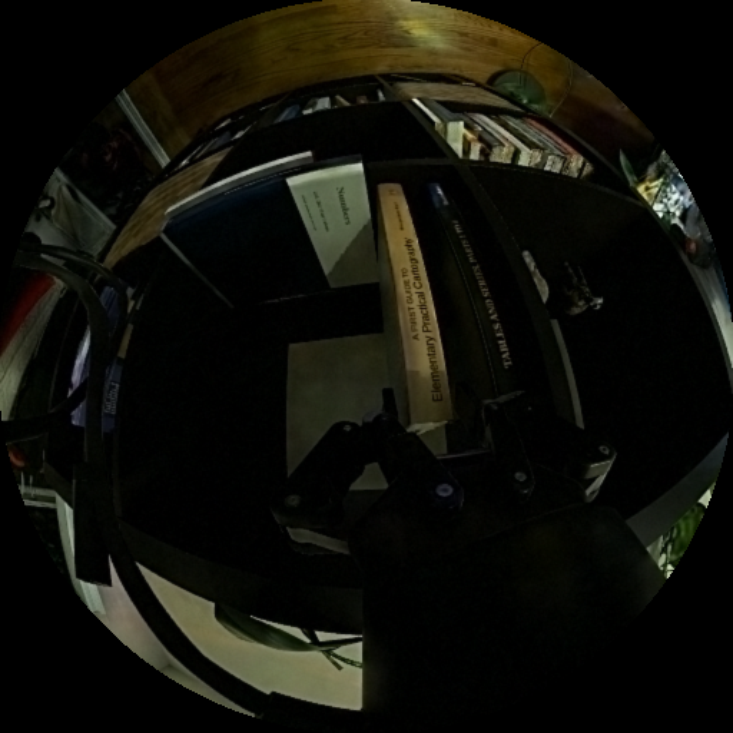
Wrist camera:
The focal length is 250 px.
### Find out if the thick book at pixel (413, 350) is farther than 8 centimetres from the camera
yep

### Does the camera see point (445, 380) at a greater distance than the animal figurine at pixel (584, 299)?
nope

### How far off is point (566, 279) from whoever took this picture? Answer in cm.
~36.9 centimetres

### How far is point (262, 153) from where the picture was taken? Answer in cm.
~40.6 centimetres

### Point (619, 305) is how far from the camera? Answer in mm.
~293 millimetres

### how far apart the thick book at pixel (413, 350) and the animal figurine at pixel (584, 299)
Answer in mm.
~373 millimetres

